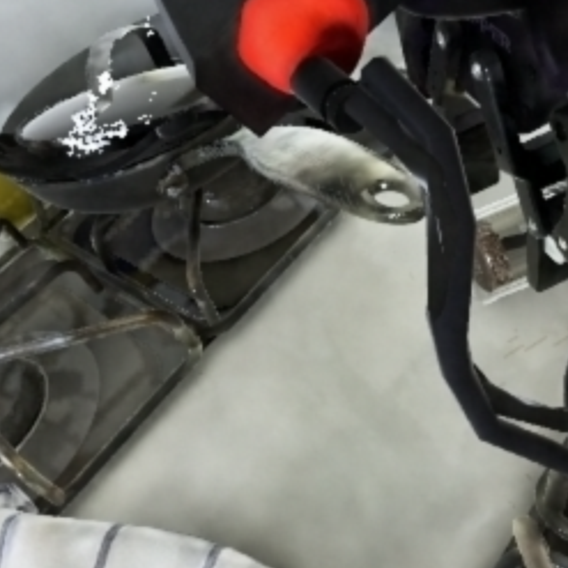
How far off is the spot at (8, 523) from the black utensil @ (8, 157), in inches? No need to be exact. Reply in plain English.
From the black utensil @ (8, 157) to the spot at (8, 523) it is 9 inches.

Tell me if the burner grate @ (63, 500) is farther away than the black utensil @ (8, 157). Yes or no?
No.

From the burner grate @ (63, 500), how far is the spot at (339, 187), in inches? No need to be exact. Reply in plain English.
The distance from the burner grate @ (63, 500) to the spot at (339, 187) is 8 inches.

Need depth of the spot at (339, 187) from the camera. Measure in inches. No need to be exact. Reply in plain English.
The photo places the spot at (339, 187) at a depth of 8 inches.

Checking: how far is the spot at (228, 465) from the spot at (295, 306), in inches? No need to be exact. Reply in plain English.
A straight line from the spot at (228, 465) to the spot at (295, 306) would be 4 inches long.

For this image, determine the depth of the spot at (111, 35). Measure in inches. No need to be exact. Reply in plain English.
The spot at (111, 35) is at a depth of 14 inches.

The spot at (111, 35) and the spot at (463, 447): distance, in inches? No need to be exact. Reply in plain English.
Between the spot at (111, 35) and the spot at (463, 447), the distance is 12 inches.

